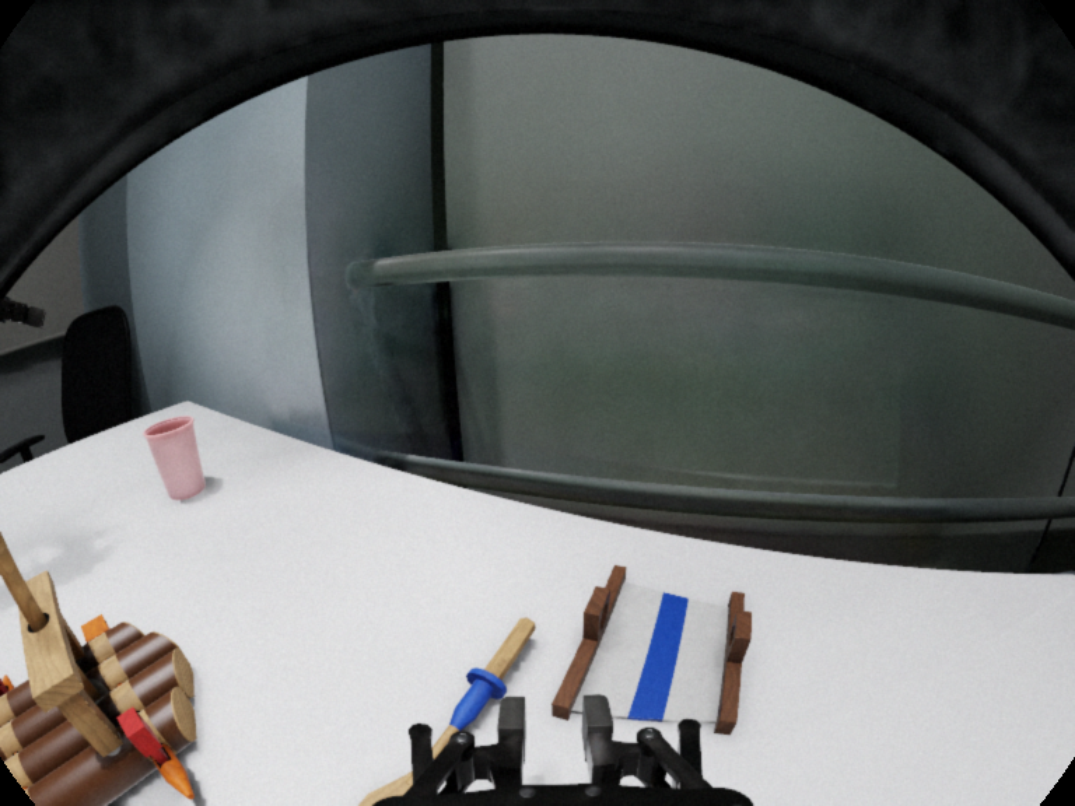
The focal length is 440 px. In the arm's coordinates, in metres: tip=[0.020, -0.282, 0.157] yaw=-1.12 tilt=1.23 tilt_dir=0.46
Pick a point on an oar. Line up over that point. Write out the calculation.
Oar: at (515, 642)
Spot straight below the gripper: (555, 785)
Error right in the picture ≈ -0.019 m
Error up in the picture ≈ 0.082 m
Picture right, in the arm's axes = (cos(yaw), sin(yaw)) = (cos(-1.12), sin(-1.12)) = (0.436, -0.900)
Picture up, in the arm's axes = (-sin(yaw), cos(yaw)) = (0.900, 0.436)
Move = error right × picture right + error up × picture up = -0.019 × (0.436, -0.900) + 0.082 × (0.900, 0.436) = (0.066, 0.053) m
Target = tip + move = (0.020, -0.282) + (0.066, 0.053) = (0.086, -0.229) m
Length of the move = √(0.066² + 0.053²) = 0.085 m
Lined up already (within 0.02 m)? 0.085 ≥ 0.02, so no
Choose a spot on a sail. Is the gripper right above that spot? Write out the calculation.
Sail: at (633, 656)
Spot straight below the gripper: (555, 785)
Error right in the picture ≈ 0.048 m
Error up in the picture ≈ 0.078 m
Picture right, in the arm's axes = (cos(yaw), sin(yaw)) = (cos(-1.12), sin(-1.12)) = (0.436, -0.900)
Picture up, in the arm's axes = (-sin(yaw), cos(yaw)) = (0.900, 0.436)
Move = error right × picture right + error up × picture up = 0.048 × (0.436, -0.900) + 0.078 × (0.900, 0.436) = (0.091, -0.009) m
Target = tip + move = (0.020, -0.282) + (0.091, -0.009) = (0.111, -0.291) m
Length of the move = √(0.091² + (-0.009)²) = 0.091 m
Lined up (within 0.02 m)? 0.091 ≥ 0.02, so no
